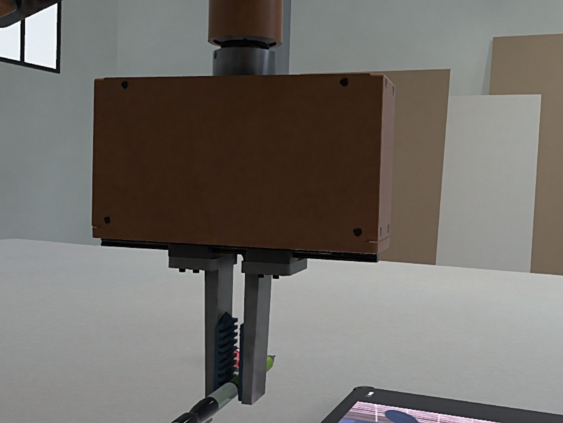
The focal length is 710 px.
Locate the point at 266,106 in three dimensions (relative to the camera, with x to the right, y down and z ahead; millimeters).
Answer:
(-7, -53, 355)

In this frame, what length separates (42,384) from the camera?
570mm

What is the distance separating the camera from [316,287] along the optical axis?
1.13 m

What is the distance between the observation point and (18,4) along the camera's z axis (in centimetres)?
23.0

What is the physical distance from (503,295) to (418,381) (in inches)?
21.77

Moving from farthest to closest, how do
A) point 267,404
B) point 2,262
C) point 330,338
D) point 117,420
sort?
point 2,262
point 330,338
point 267,404
point 117,420

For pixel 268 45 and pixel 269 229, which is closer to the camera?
pixel 269 229

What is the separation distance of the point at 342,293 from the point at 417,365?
411mm

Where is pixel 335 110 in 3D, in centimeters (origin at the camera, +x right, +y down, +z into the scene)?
(2.6, -5.0, 34.5)

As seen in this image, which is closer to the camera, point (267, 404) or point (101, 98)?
point (101, 98)

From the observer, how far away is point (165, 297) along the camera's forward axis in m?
0.99

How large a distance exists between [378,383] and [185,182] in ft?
1.04

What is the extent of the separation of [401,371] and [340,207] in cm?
34.4

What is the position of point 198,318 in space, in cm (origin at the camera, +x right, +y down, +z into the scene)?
(-10.1, 13.0, 85.3)

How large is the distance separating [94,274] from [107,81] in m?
0.86

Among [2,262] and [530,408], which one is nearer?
[530,408]

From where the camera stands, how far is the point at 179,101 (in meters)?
0.37

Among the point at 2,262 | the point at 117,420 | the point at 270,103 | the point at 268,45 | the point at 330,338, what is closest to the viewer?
the point at 270,103

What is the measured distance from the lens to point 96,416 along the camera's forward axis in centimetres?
50.2

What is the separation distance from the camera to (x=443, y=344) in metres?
0.76

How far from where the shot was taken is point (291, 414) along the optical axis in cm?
51.9

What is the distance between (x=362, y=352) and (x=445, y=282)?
0.56 m

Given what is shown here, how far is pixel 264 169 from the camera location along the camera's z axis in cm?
35.7
